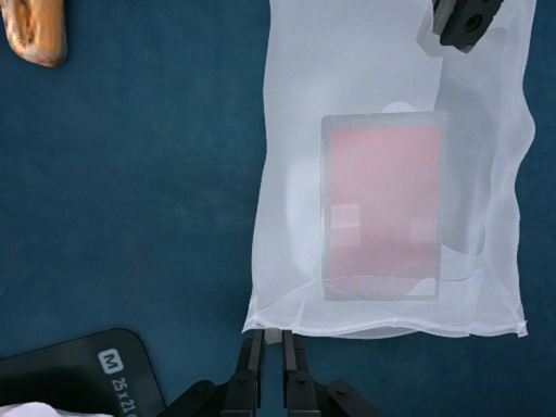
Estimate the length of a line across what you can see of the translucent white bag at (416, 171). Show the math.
Actual size ≈ 13.5 cm
Edges: (262, 170), (516, 173)
Size in pixels = √((516 − 262)² + (173 − 170)²) = 254 px
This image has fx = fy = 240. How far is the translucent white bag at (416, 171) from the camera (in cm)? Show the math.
Depth = focal length × actual size / size in pixels = 240 × 13.5 / 254 = 12.8 cm
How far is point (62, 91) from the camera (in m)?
0.165
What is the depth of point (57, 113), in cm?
16.7
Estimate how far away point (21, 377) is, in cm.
18.5
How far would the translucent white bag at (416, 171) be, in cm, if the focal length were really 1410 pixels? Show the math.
Depth = focal length × actual size / size in pixels = 1410 × 13.5 / 254 = 74.9 cm
